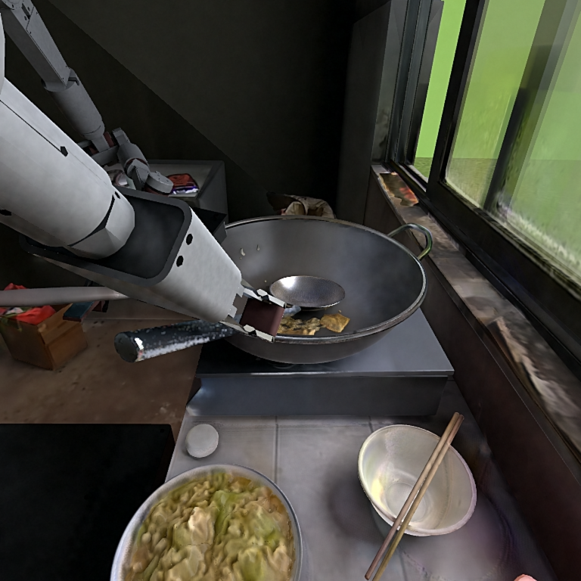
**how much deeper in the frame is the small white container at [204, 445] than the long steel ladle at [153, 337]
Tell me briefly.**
26.4 centimeters, approximately.

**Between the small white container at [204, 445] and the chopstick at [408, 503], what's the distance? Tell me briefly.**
Around 25.7 centimeters, point to point.

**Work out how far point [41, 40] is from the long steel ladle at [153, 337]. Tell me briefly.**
Close to 71.2 centimeters.

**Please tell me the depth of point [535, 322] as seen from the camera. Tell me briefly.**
Approximately 52.9 centimeters.

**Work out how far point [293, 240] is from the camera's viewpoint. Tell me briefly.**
69.6 centimeters from the camera.

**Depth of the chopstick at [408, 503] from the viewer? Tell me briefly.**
Estimated at 38.5 centimeters.

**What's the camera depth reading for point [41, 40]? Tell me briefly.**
Estimated at 64.1 centimeters.

